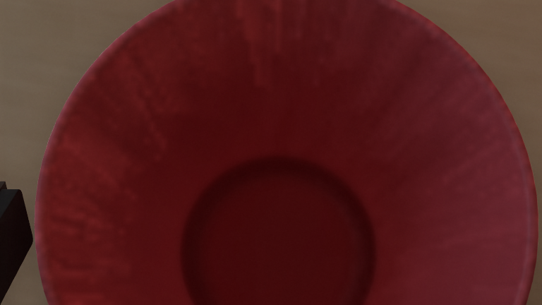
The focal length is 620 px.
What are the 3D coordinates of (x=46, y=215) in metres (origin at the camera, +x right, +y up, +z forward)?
(-0.034, -0.010, 0.094)

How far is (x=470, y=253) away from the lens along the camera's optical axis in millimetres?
110

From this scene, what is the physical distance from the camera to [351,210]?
173mm

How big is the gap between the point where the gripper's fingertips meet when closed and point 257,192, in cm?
6.9

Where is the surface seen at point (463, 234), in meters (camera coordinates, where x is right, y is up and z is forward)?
(0.036, -0.015, 0.114)

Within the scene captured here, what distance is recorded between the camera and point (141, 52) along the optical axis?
105 mm

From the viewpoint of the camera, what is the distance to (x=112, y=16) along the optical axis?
193mm

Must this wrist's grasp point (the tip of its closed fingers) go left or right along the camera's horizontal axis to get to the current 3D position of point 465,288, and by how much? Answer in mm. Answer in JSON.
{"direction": "right", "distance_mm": 30}

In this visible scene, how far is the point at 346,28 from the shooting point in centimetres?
11.2

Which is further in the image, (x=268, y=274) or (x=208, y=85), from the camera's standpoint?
(x=268, y=274)

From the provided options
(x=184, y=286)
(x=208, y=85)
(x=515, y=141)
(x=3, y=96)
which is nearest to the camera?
(x=515, y=141)

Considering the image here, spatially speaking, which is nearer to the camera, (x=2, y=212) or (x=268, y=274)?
(x=2, y=212)

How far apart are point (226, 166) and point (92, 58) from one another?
0.187 ft

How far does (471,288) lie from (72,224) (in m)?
0.068

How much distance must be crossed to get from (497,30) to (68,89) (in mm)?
133

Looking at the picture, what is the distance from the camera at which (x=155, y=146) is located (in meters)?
0.130

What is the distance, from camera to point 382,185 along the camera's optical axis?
0.496ft

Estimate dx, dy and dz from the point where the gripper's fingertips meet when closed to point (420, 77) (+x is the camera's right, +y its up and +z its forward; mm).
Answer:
(23, 24, 5)

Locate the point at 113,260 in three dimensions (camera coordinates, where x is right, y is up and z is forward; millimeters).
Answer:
(-30, -20, 116)

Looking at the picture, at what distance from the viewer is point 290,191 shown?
17.6 centimetres

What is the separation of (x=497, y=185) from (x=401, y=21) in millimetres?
32

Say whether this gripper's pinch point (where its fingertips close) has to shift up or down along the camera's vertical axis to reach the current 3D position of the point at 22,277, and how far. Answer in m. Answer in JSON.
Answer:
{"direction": "down", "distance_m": 0.024}

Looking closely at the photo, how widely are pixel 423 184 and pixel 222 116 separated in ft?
0.156

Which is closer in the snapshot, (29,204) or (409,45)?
(409,45)

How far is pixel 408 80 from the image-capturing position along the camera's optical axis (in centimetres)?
11.5

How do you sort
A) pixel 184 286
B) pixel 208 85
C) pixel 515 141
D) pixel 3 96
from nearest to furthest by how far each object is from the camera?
pixel 515 141 → pixel 208 85 → pixel 184 286 → pixel 3 96
